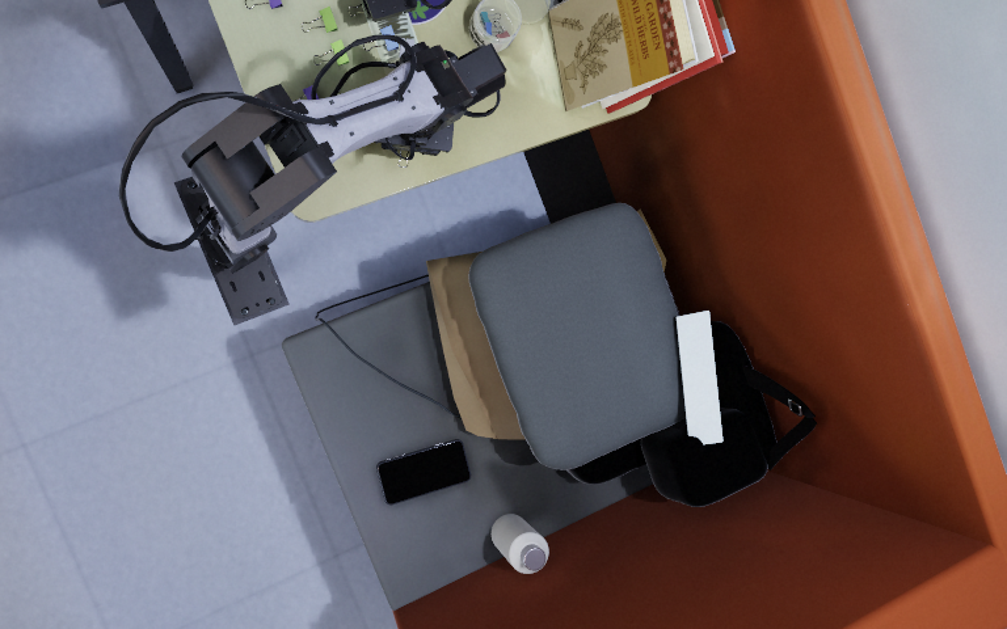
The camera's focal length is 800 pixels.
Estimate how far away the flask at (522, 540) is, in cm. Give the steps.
Physical size ≈ 7.0 cm
Endpoints: (505, 558), (533, 529)
Size in the image = √((533 - 505)² + (558 - 529)²) = 40 px
Depth = focal length · physical size / size in the image = 800 · 7.0 / 40 = 140.0 cm
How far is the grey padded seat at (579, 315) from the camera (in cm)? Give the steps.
Physical size ≈ 38.8 cm
Endpoints: (546, 225), (627, 444)
Size in the image = √((627 - 546)² + (444 - 225)²) = 233 px
Depth = focal length · physical size / size in the image = 800 · 38.8 / 233 = 133.2 cm
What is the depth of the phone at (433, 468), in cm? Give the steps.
Physical size ≈ 16.3 cm
Endpoints: (380, 484), (466, 459)
Size in the image = √((466 - 380)² + (484 - 459)²) = 90 px
Depth = focal length · physical size / size in the image = 800 · 16.3 / 90 = 144.9 cm
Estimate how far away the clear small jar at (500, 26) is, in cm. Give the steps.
Physical size ≈ 7.8 cm
Endpoints: (469, 26), (520, 26)
Size in the image = 520 - 469 = 51 px
Depth = focal length · physical size / size in the image = 800 · 7.8 / 51 = 122.4 cm
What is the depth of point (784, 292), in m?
1.172
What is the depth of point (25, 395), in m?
1.724
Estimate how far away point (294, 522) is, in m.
1.857
